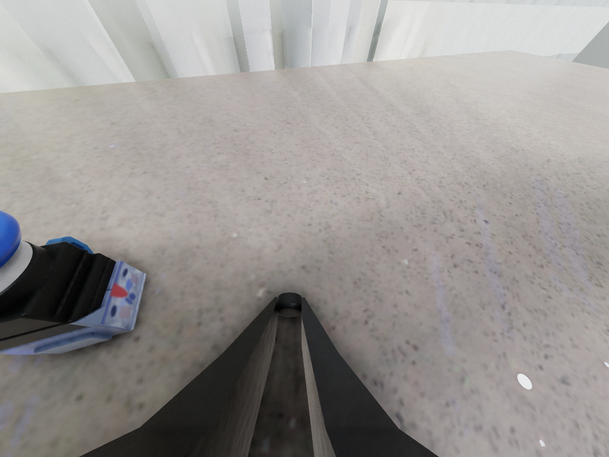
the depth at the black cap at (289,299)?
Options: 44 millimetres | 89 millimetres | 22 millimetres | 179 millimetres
89 millimetres
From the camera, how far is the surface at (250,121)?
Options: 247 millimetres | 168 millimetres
247 millimetres
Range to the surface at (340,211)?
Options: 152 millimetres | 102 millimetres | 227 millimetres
152 millimetres
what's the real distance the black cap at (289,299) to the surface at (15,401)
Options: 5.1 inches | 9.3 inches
5.1 inches
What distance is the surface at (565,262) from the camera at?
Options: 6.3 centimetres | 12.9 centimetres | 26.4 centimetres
12.9 centimetres
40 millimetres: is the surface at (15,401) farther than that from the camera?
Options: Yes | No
Yes
